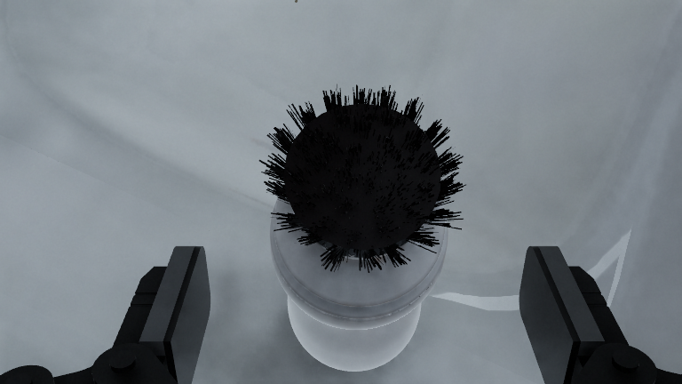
<question>Which is farther from the spot the photo was taken from, the surface at (379, 226) or the surface at (444, 149)?</question>
<answer>The surface at (444, 149).</answer>
<question>Could you estimate how much farther the surface at (321, 60) is from the camera than the surface at (435, 181), in meters?</question>
<answer>~0.297 metres.</answer>
<question>Quick one: depth of the surface at (432, 208), in meters?</question>
<answer>~0.118 metres.</answer>
<question>Estimate the camera's range to the surface at (440, 210). (in meters)</question>
<answer>~0.118 metres.</answer>
<question>Camera-to-surface at (612, 363) range, in meters?</question>
<answer>~0.133 metres.</answer>
<question>how far between the surface at (432, 208) and the surface at (435, 181)
(in meters)</question>
<answer>~0.005 metres.</answer>
<question>Say how far the surface at (440, 210) is from the surface at (444, 149). (in meters)</question>
<answer>~0.242 metres.</answer>
<question>Estimate the distance that separates the surface at (612, 363) and the surface at (379, 226). (in meters)</question>
<answer>~0.057 metres.</answer>
